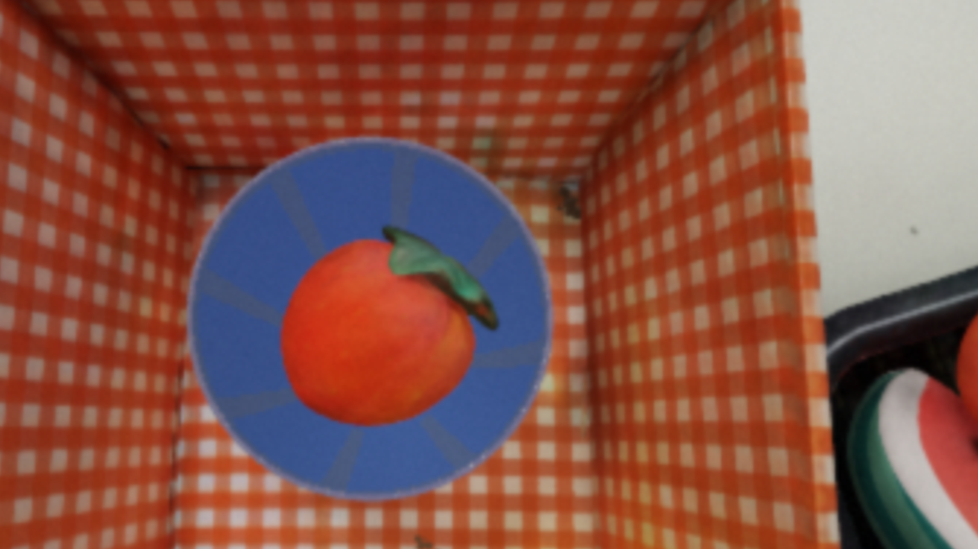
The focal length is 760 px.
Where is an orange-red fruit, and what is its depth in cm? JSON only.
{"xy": [398, 334], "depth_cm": 18.1}
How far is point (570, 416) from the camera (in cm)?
23.5
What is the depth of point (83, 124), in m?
0.192
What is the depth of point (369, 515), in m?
0.231
